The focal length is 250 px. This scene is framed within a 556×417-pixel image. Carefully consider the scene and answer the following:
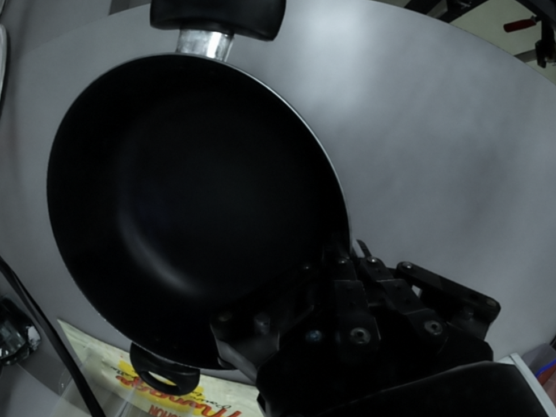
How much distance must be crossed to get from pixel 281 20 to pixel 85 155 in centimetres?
19.9

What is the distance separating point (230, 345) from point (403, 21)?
29.5 cm

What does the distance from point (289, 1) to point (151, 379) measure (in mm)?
419

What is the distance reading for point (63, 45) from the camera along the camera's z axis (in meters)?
0.19

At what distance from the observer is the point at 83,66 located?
206 mm

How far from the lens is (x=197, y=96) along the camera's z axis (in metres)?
0.20

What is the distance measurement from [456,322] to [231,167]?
0.691ft

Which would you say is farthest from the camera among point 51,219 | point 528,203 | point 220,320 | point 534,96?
point 528,203

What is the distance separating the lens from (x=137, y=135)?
0.22m

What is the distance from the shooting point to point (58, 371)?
1.325 ft

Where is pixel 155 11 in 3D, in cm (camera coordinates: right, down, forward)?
(-7.1, -11.4, 9.9)

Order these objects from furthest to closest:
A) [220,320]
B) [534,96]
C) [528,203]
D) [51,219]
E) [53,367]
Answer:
[53,367] > [528,203] > [534,96] > [51,219] > [220,320]

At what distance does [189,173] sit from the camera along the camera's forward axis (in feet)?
0.77

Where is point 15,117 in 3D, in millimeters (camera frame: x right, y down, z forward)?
(-441, -153, 225)

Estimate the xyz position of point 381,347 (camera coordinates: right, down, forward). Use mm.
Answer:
(34, 45, 68)

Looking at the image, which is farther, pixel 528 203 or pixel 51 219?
pixel 528 203

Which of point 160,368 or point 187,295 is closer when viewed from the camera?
point 160,368

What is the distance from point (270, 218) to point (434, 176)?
0.18m

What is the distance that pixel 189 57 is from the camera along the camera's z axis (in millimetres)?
109

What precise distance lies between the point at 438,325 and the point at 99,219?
29.0 cm

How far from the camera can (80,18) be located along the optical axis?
0.18 metres

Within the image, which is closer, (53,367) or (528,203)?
(528,203)

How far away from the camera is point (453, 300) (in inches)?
3.36
